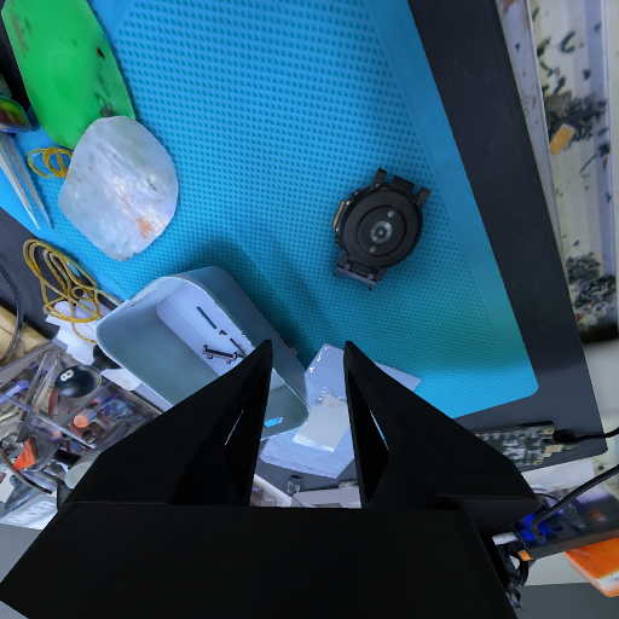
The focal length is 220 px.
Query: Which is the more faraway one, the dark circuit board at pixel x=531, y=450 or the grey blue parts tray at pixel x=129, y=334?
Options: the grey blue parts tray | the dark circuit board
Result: the dark circuit board
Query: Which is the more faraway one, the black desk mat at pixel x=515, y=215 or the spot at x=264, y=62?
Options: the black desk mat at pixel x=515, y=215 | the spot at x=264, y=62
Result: the black desk mat at pixel x=515, y=215
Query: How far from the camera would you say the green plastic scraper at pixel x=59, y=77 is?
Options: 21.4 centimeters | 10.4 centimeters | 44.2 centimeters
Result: 10.4 centimeters
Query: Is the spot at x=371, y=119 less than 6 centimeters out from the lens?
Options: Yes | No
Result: No
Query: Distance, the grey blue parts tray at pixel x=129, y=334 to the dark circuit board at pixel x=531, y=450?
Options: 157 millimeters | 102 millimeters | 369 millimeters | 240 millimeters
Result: 369 millimeters
